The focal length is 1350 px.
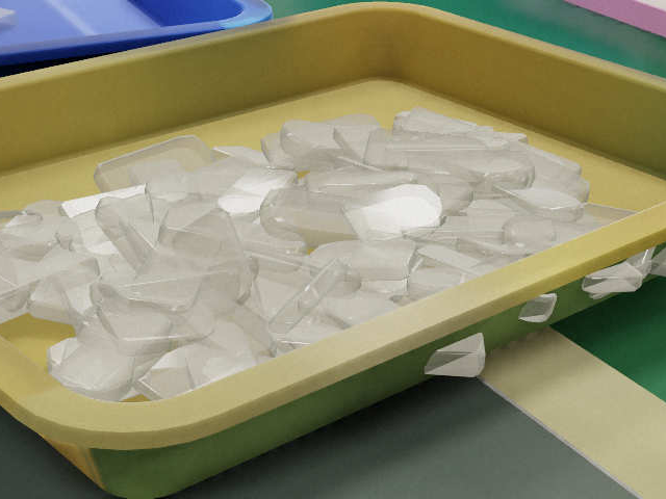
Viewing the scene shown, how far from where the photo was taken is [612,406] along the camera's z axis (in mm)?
395

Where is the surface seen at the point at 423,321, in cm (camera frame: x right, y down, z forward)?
(2.4, 1.9, 36.2)

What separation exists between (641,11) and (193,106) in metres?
0.337

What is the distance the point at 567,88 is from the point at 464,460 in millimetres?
251

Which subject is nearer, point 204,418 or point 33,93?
point 204,418

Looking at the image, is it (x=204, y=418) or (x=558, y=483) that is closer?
(x=204, y=418)

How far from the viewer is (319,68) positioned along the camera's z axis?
2.063 feet

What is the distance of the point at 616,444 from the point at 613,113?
217 mm

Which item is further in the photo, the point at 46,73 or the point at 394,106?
the point at 394,106

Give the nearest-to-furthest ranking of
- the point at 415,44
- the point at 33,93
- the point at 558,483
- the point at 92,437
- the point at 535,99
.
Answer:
the point at 92,437, the point at 558,483, the point at 33,93, the point at 535,99, the point at 415,44

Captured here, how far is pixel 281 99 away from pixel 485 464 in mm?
286

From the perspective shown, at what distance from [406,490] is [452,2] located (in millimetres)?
546

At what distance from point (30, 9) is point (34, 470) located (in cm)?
44.3

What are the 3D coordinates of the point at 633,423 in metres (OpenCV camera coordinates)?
(0.086, 0.050, 0.387)

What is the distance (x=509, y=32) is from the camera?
24.07 inches

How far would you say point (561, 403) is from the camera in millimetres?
395

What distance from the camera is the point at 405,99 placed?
0.623m

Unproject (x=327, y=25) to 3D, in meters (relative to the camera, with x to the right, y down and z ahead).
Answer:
(-0.003, -0.105, 0.630)

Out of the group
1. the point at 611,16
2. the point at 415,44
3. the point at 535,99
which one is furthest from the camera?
the point at 611,16

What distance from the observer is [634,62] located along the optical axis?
2.444 feet

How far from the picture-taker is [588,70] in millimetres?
569

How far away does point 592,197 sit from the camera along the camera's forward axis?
1.716ft

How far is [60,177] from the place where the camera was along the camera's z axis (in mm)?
531
